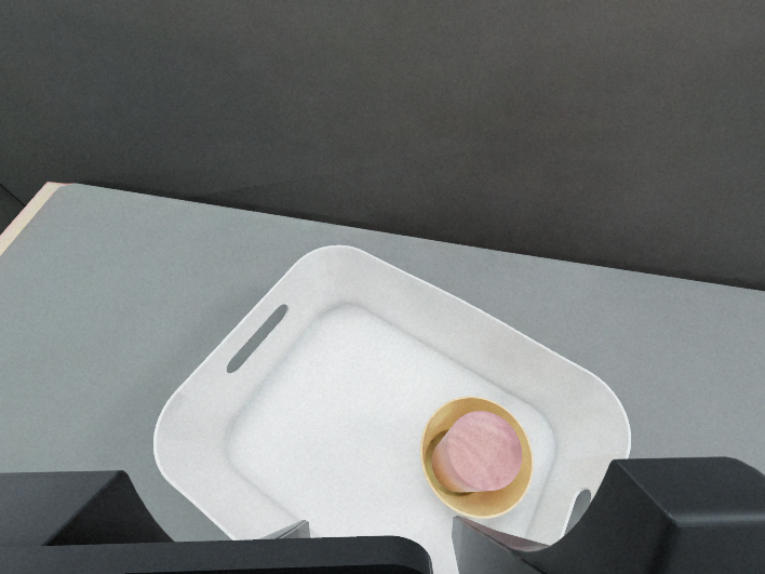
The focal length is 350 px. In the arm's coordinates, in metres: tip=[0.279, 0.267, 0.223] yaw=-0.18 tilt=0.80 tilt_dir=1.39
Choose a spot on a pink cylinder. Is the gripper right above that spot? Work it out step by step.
Pink cylinder: at (487, 445)
Where the gripper would land: (382, 509)
Gap right in the image ≈ 0.063 m
Gap up in the image ≈ 0.036 m
Image right, in the arm's axes = (cos(yaw), sin(yaw)) = (cos(-0.18), sin(-0.18)) = (0.984, -0.179)
Image up, in the arm's axes = (-sin(yaw), cos(yaw)) = (0.179, 0.984)
Move = gap right × image right + gap up × image up = 0.063 × (0.984, -0.179) + 0.036 × (0.179, 0.984) = (0.068, 0.024) m
Goal = tip + move = (0.279, 0.267) + (0.068, 0.024) = (0.347, 0.291) m
Length of the move = √(0.068² + 0.024²) = 0.072 m
Lined up (within 0.02 m)? 0.072 ≥ 0.02, so no
